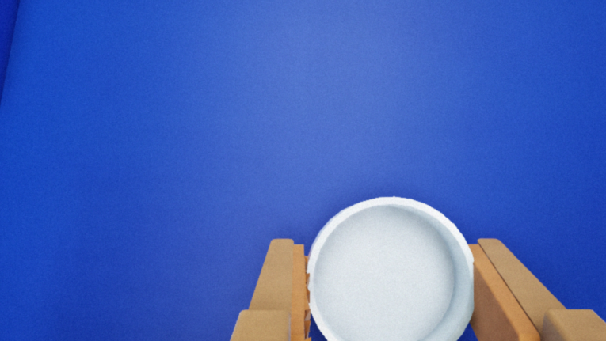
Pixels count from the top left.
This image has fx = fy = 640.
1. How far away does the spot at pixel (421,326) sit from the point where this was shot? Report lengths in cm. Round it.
13 centimeters
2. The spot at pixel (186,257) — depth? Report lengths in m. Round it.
0.16 meters
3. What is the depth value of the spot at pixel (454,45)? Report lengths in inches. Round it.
6 inches
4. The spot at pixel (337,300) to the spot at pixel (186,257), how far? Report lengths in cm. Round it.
5 centimeters
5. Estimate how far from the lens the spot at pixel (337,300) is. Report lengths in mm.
127 millimeters
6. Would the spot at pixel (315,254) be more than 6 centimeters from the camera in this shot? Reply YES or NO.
YES
